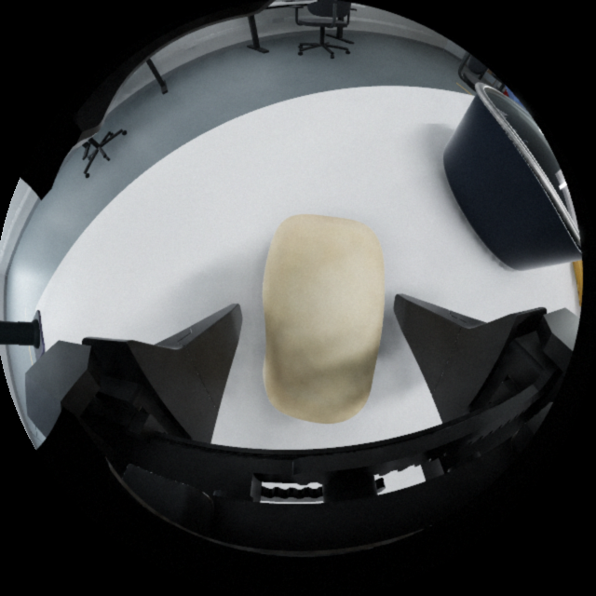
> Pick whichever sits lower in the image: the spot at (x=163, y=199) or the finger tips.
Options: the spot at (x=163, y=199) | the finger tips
the finger tips
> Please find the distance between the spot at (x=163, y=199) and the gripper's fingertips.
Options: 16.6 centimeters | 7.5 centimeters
16.6 centimeters
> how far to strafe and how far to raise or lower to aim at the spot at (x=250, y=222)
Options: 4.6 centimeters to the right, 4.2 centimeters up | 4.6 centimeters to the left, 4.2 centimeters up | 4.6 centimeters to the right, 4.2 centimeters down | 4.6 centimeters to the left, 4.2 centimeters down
4.6 centimeters to the left, 4.2 centimeters up
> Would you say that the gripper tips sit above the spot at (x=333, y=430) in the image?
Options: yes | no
yes
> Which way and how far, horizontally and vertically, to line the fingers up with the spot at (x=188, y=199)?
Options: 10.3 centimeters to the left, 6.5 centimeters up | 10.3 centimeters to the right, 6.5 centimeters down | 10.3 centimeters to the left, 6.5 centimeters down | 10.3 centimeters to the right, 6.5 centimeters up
10.3 centimeters to the left, 6.5 centimeters up
